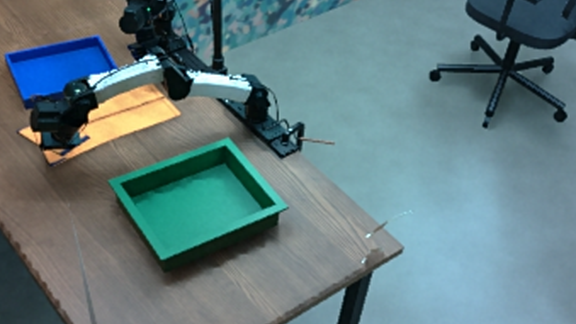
- Checking: how far is point 50,285 from my camera right now, in centimeters? No need to be exact.
- Maybe 193 centimetres.
- Is the green container near 182,211 nearer to the point the photo was taken from than point 109,58?
- Yes.
- Checking: how far is point 50,285 from the green container near 182,211, in centimeters? No need to be exact.
- They're about 39 centimetres apart.
- Tell me which of point 133,67 and point 510,202 is more distant from the lens.
- It's point 510,202.
- How far off is point 46,211 from whoever took this picture, in centimeters? No need to be exact.
- Somewhere near 209 centimetres.
